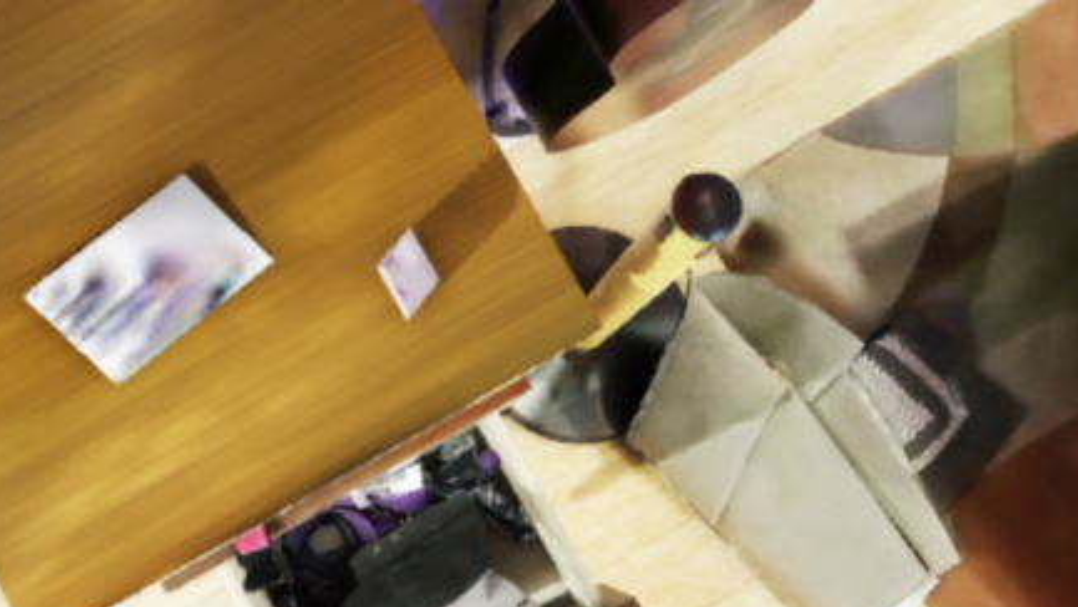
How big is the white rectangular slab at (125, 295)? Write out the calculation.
Real span ≈ 11.1 cm
Opposite edges: (70, 340), (226, 215)
Apparent span = √((226 - 70)² + (340 - 215)²) = 200 px
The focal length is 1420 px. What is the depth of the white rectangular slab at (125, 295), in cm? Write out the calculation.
Depth = focal length × real span / apparent span = 1420 × 11.1 / 200 = 78.8 cm
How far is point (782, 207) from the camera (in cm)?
235.3
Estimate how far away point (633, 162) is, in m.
2.35
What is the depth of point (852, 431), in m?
2.23
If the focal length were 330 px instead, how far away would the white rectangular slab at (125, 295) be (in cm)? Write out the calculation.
Depth = focal length × real span / apparent span = 330 × 11.1 / 200 = 18.3 cm
